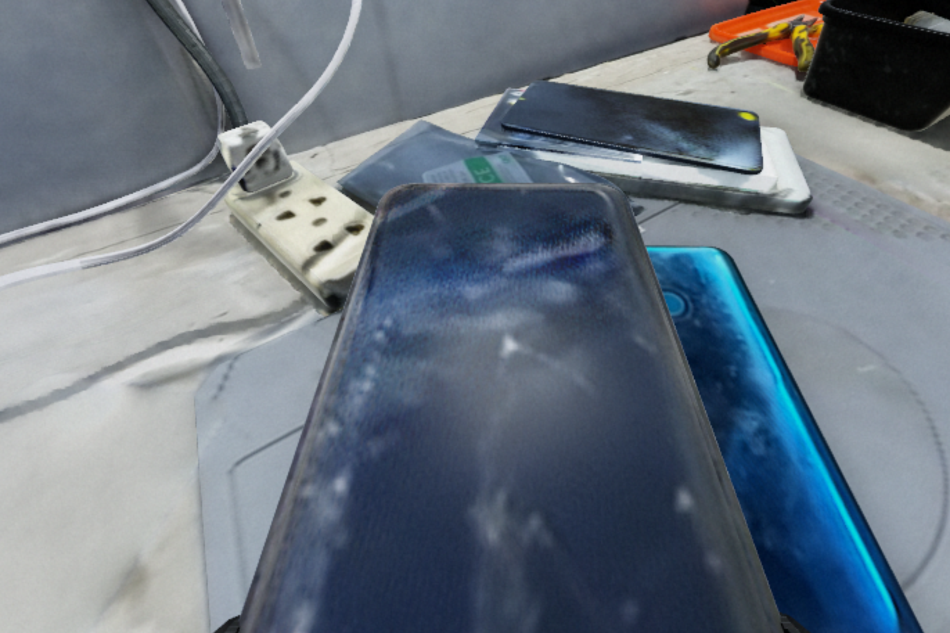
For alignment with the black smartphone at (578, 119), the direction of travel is right.
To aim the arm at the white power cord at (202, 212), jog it 11.7 cm to the left and 7.6 cm up.
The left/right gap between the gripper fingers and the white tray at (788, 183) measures 15.9 cm to the right.
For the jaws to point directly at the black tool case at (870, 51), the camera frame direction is up.
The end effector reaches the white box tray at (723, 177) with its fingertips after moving 12.1 cm to the right, 10.1 cm up and 14.7 cm forward.
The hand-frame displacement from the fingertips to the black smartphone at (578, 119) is 4.6 cm to the right, 14.3 cm up and 18.0 cm forward.
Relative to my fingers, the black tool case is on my right.
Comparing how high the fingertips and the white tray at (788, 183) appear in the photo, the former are lower.
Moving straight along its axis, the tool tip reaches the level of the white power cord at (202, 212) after 8.1 cm.
